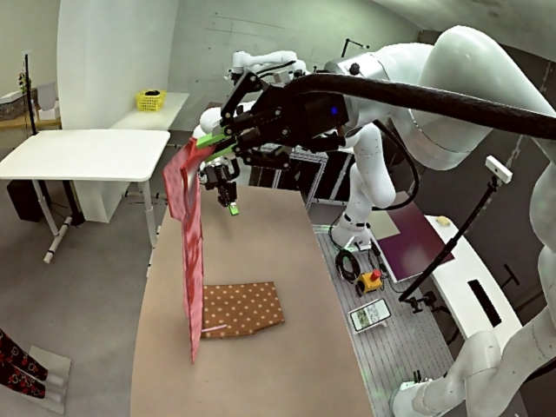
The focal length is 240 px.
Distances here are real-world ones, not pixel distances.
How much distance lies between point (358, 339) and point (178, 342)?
615mm

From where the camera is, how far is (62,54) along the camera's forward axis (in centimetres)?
86.4

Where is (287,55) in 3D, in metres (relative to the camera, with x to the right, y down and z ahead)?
(0.068, -1.146, 1.538)

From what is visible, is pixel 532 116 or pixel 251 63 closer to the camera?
pixel 532 116

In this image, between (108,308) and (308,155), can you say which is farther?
(308,155)

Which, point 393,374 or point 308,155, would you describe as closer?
point 393,374

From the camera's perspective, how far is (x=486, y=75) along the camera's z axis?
0.11 m

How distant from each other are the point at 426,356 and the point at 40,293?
2374 mm

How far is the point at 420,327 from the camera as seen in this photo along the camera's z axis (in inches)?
32.24

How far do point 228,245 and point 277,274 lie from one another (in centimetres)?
19.6

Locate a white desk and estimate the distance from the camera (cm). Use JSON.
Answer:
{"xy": [124, 147], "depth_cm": 116.2}

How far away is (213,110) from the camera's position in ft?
2.24

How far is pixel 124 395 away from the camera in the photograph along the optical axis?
33.44 inches

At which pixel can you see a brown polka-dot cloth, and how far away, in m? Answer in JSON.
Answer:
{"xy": [230, 309], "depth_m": 0.601}

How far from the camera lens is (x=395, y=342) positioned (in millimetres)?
753

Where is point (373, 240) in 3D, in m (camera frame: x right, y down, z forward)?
(0.508, 0.168, 1.191)

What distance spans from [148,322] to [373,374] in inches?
28.98

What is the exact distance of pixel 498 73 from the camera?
0.11 metres

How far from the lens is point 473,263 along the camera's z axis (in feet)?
4.31
